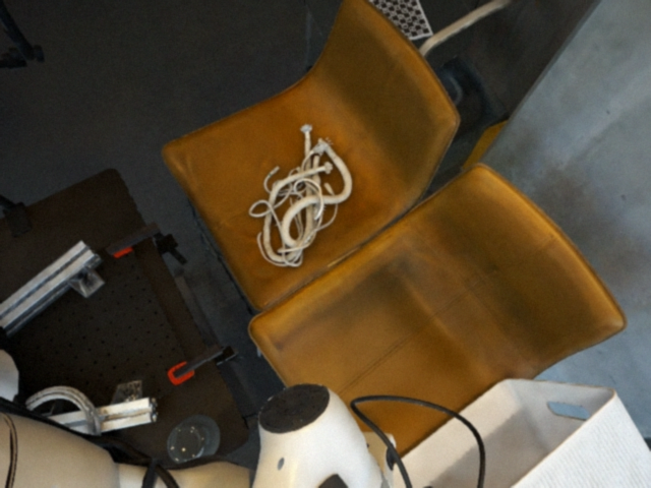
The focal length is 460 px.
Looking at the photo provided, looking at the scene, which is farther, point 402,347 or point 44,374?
point 402,347

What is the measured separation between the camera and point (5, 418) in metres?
0.238

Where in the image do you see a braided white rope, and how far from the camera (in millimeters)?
(288, 179), 1027 millimeters

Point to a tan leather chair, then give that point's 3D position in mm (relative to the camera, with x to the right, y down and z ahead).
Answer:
[393, 84], at (132, -311, 895)

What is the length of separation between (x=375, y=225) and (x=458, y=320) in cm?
26.9

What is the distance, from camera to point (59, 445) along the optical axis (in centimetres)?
24.0

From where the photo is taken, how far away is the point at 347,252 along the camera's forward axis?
3.246ft

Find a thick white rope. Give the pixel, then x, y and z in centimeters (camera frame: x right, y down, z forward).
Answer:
(303,203), at (-4.7, -8.7, 99.1)

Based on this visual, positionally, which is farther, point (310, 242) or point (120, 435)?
point (310, 242)

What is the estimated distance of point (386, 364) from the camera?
37.38 inches

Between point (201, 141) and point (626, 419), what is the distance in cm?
93.6

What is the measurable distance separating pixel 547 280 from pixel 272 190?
1.916 feet

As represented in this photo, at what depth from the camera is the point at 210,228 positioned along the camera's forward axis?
1.025m

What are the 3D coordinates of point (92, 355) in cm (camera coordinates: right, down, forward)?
(-41.3, 19.7, 81.2)

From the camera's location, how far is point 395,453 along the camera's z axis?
1.367 feet

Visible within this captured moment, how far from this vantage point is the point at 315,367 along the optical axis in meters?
0.935

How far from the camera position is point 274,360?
3.048 feet

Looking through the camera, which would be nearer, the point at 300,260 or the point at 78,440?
the point at 78,440

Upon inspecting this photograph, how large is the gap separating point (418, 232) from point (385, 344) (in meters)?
0.247

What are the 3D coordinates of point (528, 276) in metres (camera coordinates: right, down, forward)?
(0.360, 0.057, 0.815)
